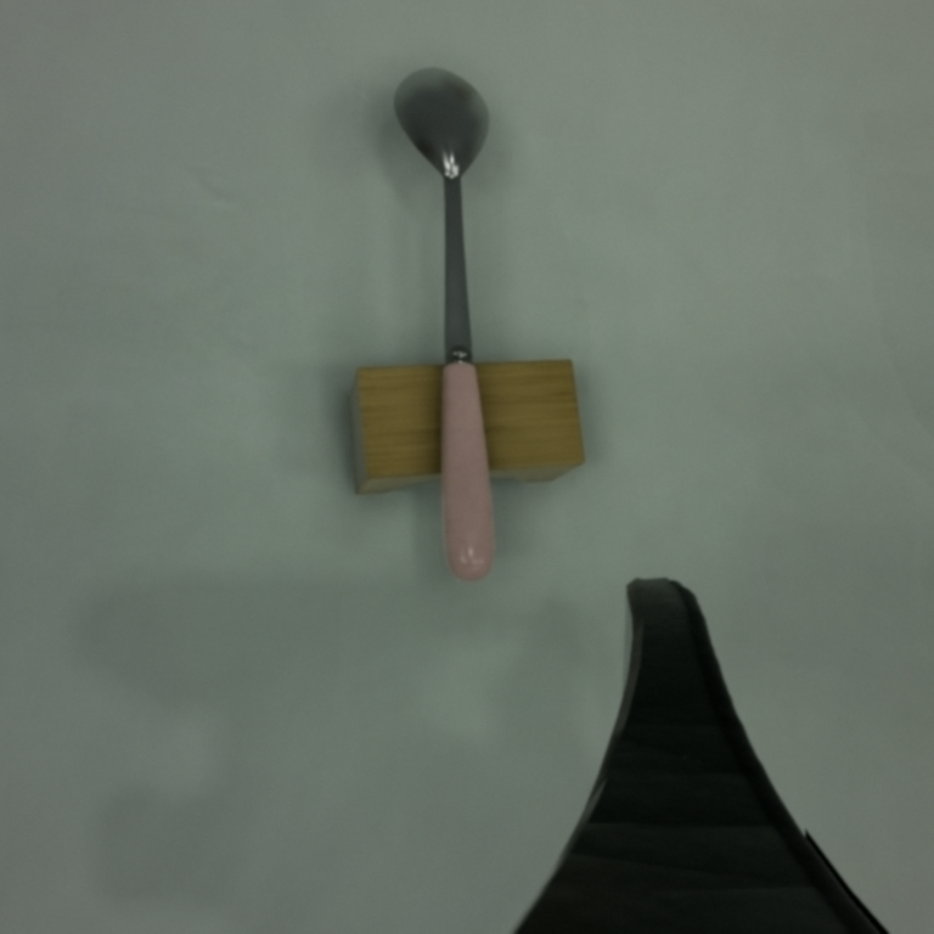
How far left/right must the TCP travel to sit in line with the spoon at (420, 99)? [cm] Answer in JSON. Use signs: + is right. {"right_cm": -6.0}
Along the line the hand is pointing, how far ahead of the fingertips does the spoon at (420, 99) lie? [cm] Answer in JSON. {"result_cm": 17.9}
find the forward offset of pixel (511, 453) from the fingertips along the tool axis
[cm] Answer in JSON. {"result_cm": 13.2}
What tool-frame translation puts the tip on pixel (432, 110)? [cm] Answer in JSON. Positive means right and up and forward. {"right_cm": -5.6, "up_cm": 4.6, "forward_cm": 17.5}
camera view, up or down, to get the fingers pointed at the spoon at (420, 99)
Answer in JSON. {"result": "up"}
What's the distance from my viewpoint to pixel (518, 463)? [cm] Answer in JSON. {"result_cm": 25.0}
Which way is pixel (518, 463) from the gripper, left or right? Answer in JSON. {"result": "left"}
